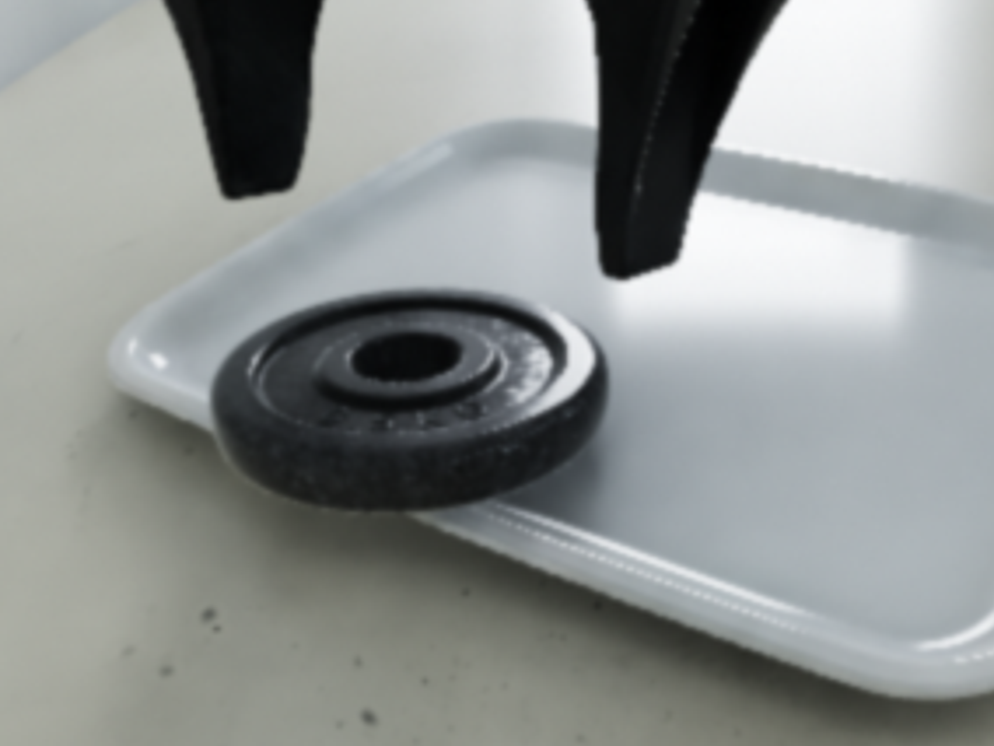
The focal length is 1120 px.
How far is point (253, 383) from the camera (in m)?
0.238
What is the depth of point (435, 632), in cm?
21.6
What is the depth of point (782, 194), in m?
0.357
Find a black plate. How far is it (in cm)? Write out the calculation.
Pixel: (411, 404)
Opposite edges: (210, 401), (608, 401)
Span in the image = 608 - 210 = 398 px
Actual span: about 8.7 cm
Distance from the camera = focal length * actual span / span in the image = 1120 * 8.7 / 398 = 24.5 cm
